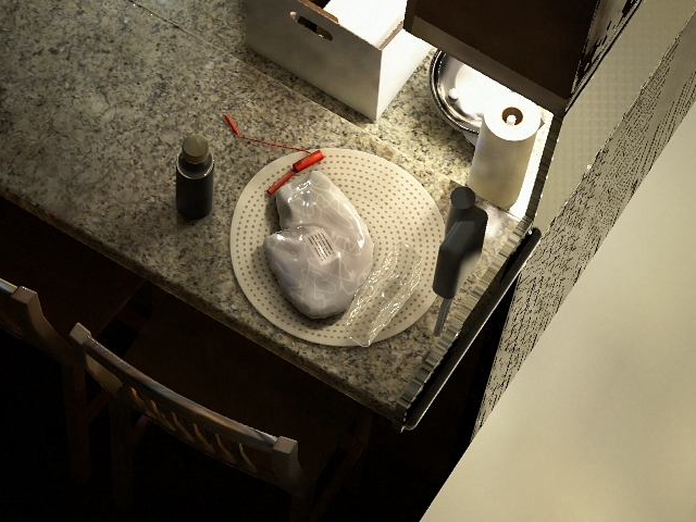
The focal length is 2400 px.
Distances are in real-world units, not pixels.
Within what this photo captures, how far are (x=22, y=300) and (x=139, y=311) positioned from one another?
1.257 metres

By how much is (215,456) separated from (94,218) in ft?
1.760

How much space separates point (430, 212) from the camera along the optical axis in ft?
15.171

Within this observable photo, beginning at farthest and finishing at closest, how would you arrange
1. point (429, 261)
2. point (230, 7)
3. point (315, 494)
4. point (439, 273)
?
point (315, 494), point (230, 7), point (429, 261), point (439, 273)

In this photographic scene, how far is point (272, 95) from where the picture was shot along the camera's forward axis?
4.725 meters

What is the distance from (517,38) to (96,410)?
5.148 ft

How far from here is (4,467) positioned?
5438mm

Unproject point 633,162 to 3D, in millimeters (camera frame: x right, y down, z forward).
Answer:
(656, -226, 5504)

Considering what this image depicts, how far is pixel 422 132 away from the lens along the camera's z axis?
4846mm

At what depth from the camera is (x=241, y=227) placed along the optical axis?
15.030ft

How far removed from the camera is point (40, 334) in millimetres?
4548

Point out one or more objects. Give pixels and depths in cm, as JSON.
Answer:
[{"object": "clear shrink wrap", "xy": [406, 280], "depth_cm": 441.9}, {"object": "dark bottle", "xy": [190, 179], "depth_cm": 444.2}, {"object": "bar chair", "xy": [284, 408], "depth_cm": 479.1}, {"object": "white box", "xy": [372, 71], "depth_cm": 470.0}]

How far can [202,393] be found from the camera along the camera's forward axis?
4794 mm

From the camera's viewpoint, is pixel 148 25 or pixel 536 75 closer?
pixel 536 75

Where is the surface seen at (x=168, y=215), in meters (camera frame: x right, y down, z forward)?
(-0.344, -0.086, 4.587)

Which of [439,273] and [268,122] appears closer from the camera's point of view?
[439,273]

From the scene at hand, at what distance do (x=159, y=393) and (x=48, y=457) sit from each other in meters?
1.213

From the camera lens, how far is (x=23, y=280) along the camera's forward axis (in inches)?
192.13
